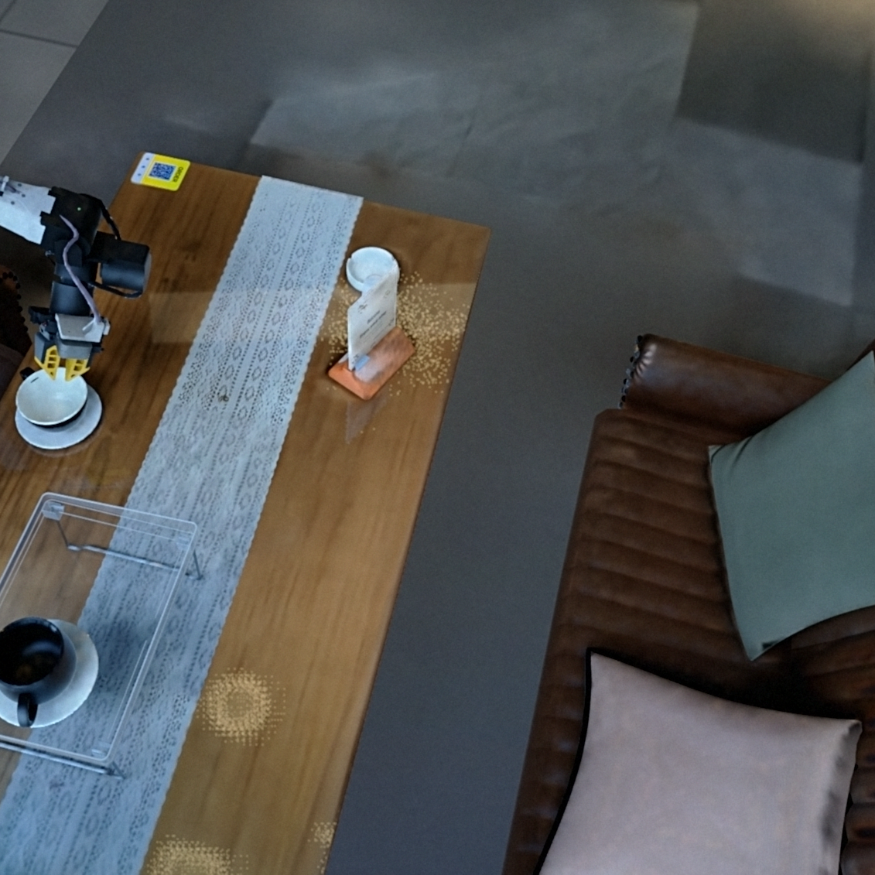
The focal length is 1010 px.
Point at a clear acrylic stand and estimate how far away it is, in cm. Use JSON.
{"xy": [59, 565], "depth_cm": 132.1}
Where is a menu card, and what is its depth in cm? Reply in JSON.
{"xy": [376, 315], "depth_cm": 160.9}
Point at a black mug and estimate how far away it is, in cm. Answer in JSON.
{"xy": [18, 671], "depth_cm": 122.8}
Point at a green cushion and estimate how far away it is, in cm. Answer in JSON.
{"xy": [820, 514], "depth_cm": 168.4}
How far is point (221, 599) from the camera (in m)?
1.459
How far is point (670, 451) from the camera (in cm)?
202.9
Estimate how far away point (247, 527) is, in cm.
152.5
